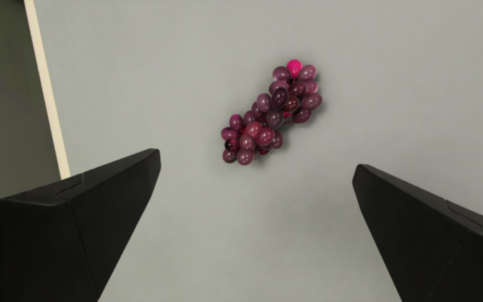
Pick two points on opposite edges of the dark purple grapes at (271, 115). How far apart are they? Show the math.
Actual size ≈ 13.6 cm
Endpoints: (228, 163), (315, 68)
Apparent size = sqrt((315 - 228)^2 + (163 - 68)^2) = 129 px
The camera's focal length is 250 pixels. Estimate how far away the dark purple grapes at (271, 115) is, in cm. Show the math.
Distance = focal length * actual size / apparent size = 250 * 13.6 / 129 = 26.4 cm
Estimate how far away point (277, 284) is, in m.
0.30
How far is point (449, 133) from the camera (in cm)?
24.8
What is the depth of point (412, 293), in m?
0.08
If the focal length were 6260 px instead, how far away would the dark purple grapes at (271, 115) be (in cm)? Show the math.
Distance = focal length * actual size / apparent size = 6260 * 13.6 / 129 = 660.0 cm
